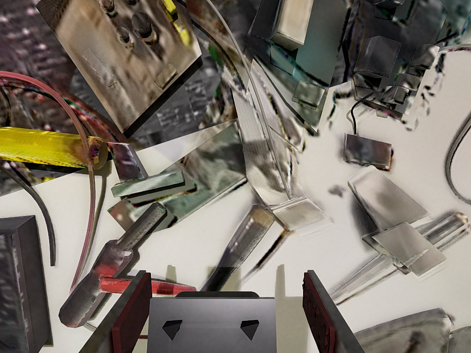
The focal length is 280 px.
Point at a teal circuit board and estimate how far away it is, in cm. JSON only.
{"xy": [278, 27], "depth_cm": 15.7}
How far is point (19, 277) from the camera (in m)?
0.195
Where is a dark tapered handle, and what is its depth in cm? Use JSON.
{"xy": [261, 219], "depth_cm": 20.6}
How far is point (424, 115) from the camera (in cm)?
21.7
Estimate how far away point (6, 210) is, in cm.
20.5
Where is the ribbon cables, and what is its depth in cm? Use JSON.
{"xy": [285, 184], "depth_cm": 21.2}
